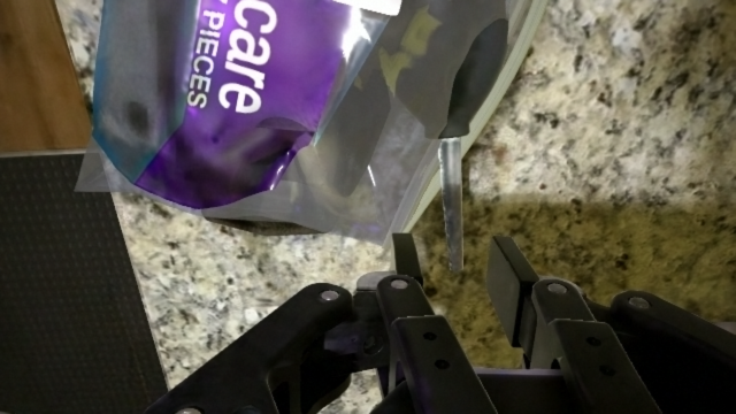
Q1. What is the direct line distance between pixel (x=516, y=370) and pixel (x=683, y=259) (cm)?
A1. 21.6cm

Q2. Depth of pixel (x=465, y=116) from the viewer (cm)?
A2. 17.9cm

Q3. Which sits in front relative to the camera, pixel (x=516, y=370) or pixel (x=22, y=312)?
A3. Pixel (x=516, y=370)

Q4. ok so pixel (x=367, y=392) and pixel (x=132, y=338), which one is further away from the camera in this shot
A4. Pixel (x=132, y=338)

